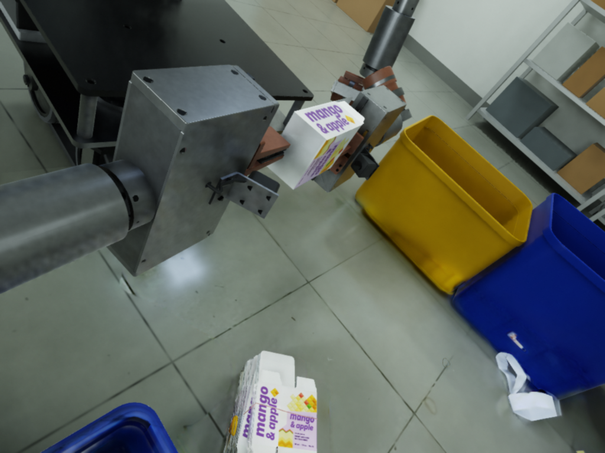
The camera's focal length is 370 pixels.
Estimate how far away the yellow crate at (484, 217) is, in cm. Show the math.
Physical size ≈ 46.9 cm
Edge pixels: (391, 146), (499, 258)
Size in pixels = √((499 − 391)² + (258 − 146)²) = 156 px
Depth = focal length × physical size ÷ size in pixels = 370 × 46.9 ÷ 156 = 111.2 cm
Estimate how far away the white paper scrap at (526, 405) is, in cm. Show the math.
Physical size ≈ 11.2 cm
Edge pixels: (511, 408), (553, 402)
Size in pixels = √((553 − 511)² + (408 − 402)²) = 42 px
Depth = focal length × physical size ÷ size in pixels = 370 × 11.2 ÷ 42 = 98.7 cm
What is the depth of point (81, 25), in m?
0.564
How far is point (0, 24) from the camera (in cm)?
105.2
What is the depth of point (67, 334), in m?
0.636
